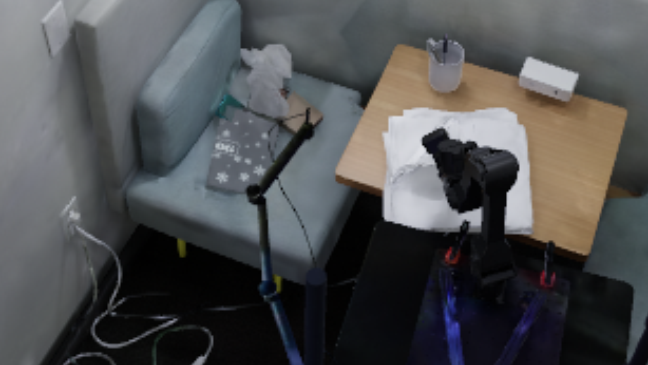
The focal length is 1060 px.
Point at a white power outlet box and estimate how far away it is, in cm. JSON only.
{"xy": [541, 81], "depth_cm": 274.8}
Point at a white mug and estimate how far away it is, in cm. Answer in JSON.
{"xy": [437, 74], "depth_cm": 276.4}
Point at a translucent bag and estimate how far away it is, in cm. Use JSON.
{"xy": [264, 79], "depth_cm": 305.9}
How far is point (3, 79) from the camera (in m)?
2.33
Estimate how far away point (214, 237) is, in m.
2.91
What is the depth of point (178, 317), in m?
3.16
